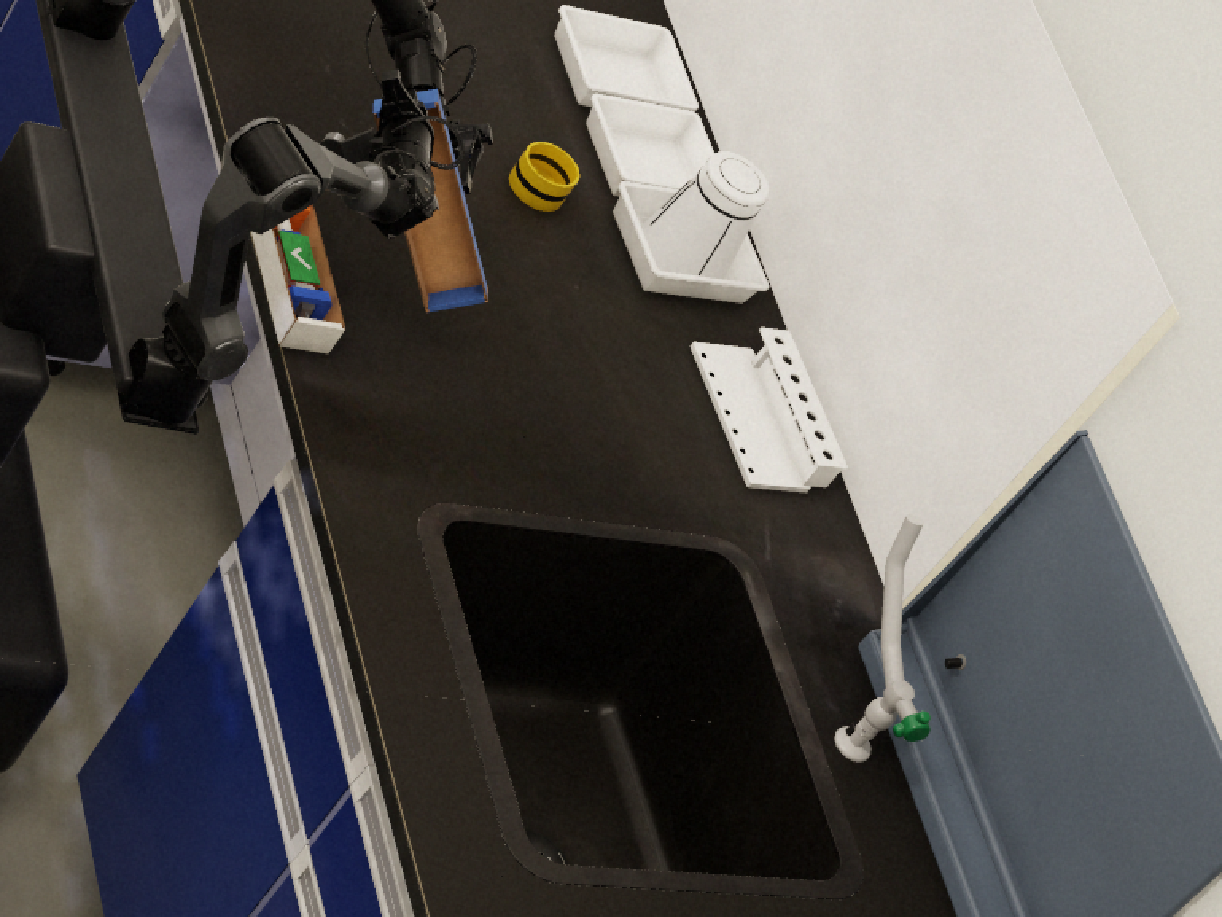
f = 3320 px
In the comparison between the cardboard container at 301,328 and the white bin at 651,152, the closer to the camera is the cardboard container.
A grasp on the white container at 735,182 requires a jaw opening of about 0.3 feet.
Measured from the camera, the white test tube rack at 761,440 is 14.4 feet away.
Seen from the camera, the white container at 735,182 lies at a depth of 14.5 feet.
